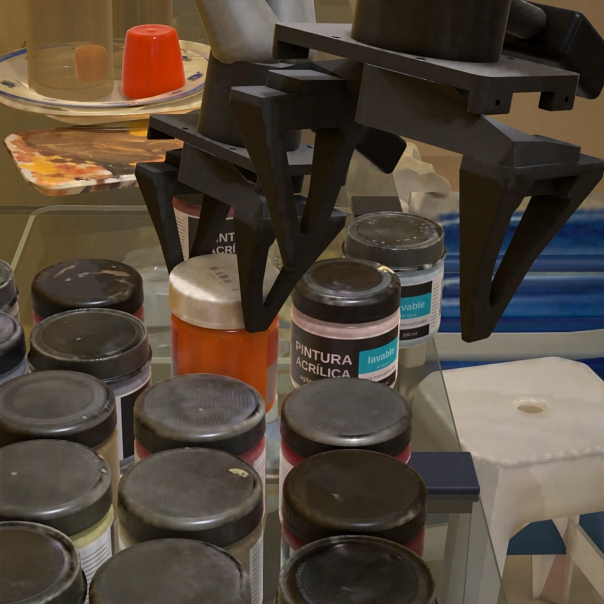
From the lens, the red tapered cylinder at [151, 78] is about 53.6 inches away.
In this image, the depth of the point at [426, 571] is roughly 23.7 inches.
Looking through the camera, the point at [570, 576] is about 86.4 inches away.
